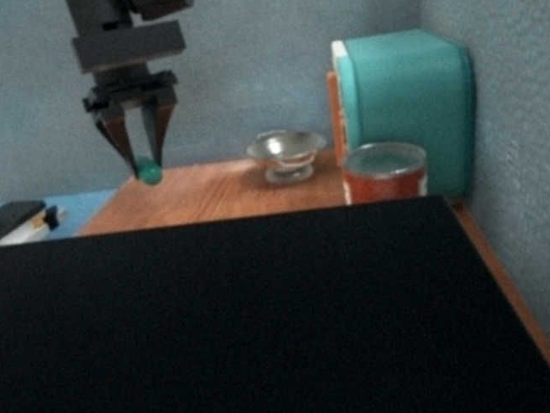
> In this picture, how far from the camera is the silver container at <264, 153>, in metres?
approx. 0.599 metres
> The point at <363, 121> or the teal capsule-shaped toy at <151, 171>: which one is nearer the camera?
the point at <363, 121>
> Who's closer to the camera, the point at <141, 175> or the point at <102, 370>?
the point at <102, 370>
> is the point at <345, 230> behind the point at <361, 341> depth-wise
yes
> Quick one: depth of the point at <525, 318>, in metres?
approx. 0.291 metres
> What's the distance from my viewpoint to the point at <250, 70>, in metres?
approx. 0.612 metres
